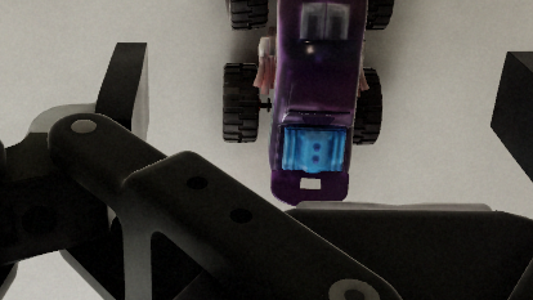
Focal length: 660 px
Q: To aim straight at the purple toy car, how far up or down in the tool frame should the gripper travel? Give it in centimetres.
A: Down: 1.3 centimeters
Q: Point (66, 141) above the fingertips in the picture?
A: No
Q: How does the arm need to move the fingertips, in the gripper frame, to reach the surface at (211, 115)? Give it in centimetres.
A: Left: 2.8 centimeters, down: 4.8 centimeters, forward: 5.5 centimeters
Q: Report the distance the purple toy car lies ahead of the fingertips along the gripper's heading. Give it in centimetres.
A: Around 1.2 centimeters
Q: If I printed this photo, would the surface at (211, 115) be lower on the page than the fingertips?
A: Yes
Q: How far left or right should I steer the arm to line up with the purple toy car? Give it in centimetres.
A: Right: 0.8 centimeters
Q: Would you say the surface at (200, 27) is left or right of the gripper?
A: Left
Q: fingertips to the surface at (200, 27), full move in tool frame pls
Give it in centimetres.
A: Left: 3.1 centimeters, down: 1.5 centimeters, forward: 6.0 centimeters
